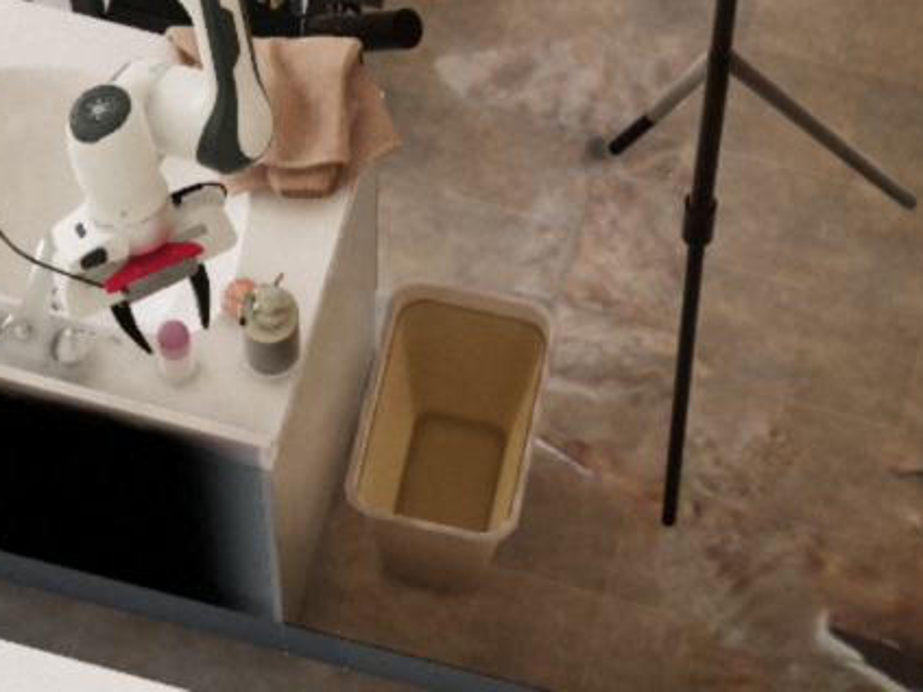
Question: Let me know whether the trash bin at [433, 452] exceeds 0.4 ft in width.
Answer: yes

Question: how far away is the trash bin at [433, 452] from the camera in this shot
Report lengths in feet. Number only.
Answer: 15.8

